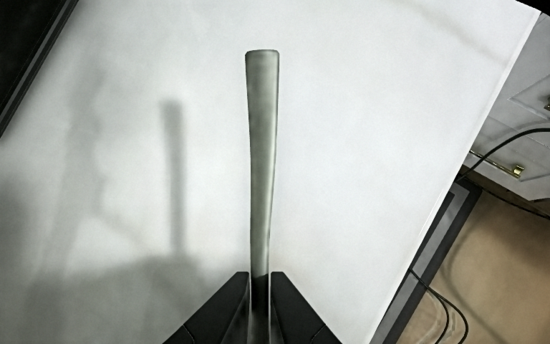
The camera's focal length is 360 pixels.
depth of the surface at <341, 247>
about 0.166 meters
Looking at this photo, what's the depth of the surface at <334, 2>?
about 0.188 meters
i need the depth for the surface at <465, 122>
about 0.176 meters
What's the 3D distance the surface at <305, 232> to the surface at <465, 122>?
about 0.095 meters
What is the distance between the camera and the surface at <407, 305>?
about 1.043 meters
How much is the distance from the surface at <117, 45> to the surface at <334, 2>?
about 0.115 meters
